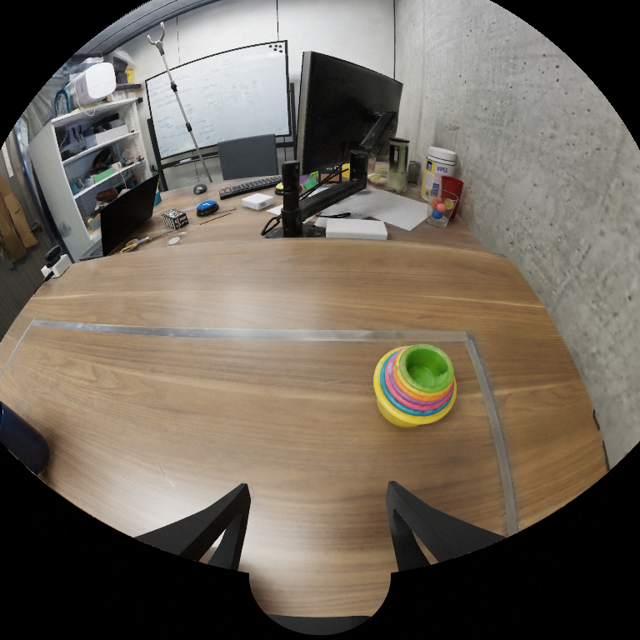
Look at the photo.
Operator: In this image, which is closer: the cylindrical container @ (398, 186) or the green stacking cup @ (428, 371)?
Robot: the green stacking cup
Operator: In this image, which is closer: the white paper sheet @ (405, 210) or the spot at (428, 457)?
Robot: the spot at (428, 457)
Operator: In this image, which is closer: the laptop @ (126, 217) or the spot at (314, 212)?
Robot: the spot at (314, 212)
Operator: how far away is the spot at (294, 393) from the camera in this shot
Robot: 27.1 centimetres
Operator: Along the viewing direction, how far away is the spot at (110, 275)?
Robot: 46.2 centimetres
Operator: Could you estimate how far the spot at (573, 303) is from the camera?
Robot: 27.9 centimetres
